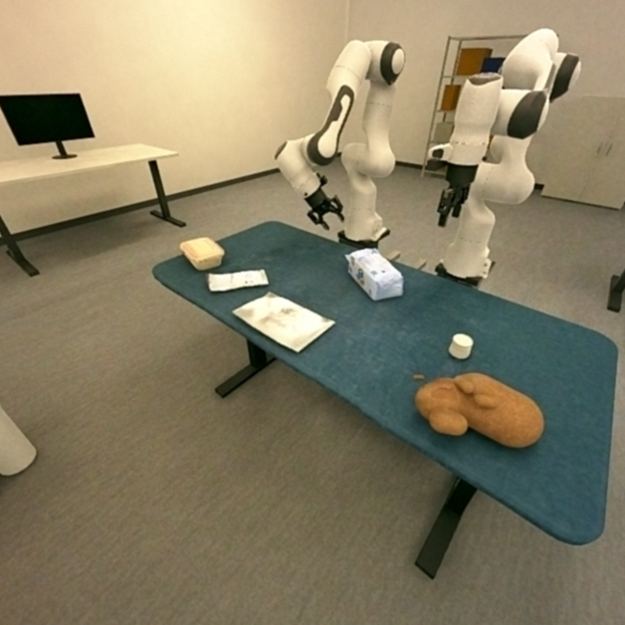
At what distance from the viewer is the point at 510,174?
101.2 cm

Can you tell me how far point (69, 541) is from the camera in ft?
3.885

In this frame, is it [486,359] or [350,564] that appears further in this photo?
[350,564]

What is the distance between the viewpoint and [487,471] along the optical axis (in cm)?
64.9

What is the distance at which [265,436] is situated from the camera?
1530 millimetres

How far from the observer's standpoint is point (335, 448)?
58.39 inches

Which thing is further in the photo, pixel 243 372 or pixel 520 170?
pixel 243 372

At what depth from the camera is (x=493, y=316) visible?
3.488 feet

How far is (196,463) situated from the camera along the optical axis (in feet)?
4.671

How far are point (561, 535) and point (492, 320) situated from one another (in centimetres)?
62.1

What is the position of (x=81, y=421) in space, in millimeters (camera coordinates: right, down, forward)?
(-1131, 535, 1591)

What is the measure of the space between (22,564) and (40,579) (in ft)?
0.323

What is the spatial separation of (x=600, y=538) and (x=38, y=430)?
242.0 cm

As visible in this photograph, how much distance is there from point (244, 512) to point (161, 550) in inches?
11.89

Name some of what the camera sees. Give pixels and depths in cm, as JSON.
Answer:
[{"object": "white plastic bag", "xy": [299, 324], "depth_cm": 96.8}, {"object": "wipes pack", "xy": [368, 272], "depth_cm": 112.6}, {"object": "small white packet", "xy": [229, 281], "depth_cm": 117.5}, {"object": "brown plush toy", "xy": [515, 427], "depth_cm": 63.5}, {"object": "beige lidded food box", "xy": [206, 247], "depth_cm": 131.4}]

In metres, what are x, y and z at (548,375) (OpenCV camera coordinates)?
(0.628, 0.169, 0.856)

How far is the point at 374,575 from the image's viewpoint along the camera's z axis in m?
1.107

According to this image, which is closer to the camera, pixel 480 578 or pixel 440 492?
pixel 480 578
